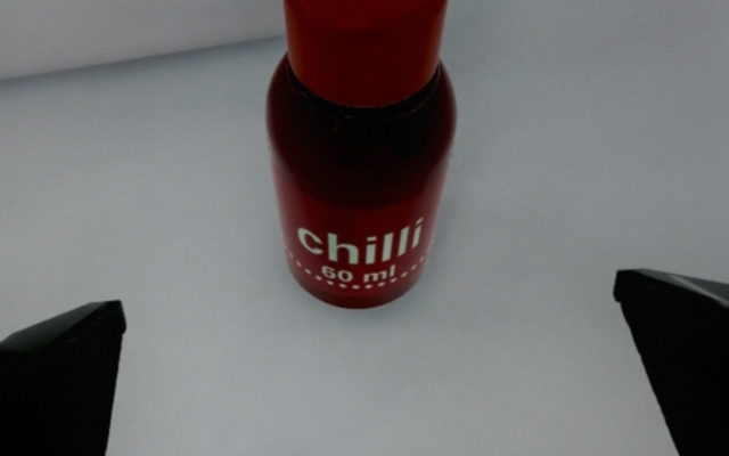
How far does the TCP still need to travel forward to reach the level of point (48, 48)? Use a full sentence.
Counting only the direction the gripper points, point (48, 48) is ahead of the jaw tips by 6 in.
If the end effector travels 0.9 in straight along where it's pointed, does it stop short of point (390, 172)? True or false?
True
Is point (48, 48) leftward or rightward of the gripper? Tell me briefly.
Point (48, 48) lies to the gripper's left.
